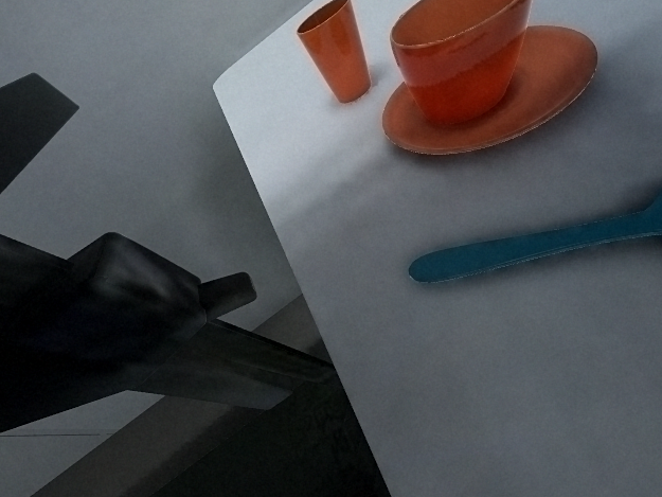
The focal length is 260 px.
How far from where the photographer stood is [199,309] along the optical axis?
0.343 feet

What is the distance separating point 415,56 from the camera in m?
0.111

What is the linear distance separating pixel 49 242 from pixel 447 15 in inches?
31.17

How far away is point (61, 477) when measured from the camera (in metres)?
1.111

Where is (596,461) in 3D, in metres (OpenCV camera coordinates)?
(0.063, 0.050, 0.056)

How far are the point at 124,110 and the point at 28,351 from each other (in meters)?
0.573

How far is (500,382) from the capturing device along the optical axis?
0.239 feet

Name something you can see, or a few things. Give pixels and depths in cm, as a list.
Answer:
- orange plate [532,94]: 11.9 cm
- orange mug [431,52]: 10.6 cm

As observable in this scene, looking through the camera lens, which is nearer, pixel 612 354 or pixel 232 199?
pixel 612 354

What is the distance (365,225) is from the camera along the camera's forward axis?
0.133m

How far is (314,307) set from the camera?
0.397 ft

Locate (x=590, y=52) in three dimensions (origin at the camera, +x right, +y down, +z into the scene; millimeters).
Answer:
(114, -85, 108)

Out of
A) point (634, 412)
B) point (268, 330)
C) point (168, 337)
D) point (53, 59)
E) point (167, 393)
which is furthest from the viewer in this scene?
point (268, 330)

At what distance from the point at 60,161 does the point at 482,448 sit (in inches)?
28.39

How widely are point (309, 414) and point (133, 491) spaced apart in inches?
32.60

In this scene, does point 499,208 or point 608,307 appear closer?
point 608,307

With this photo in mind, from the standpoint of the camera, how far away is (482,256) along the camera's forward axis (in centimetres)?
9.0

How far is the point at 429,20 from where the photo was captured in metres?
0.137
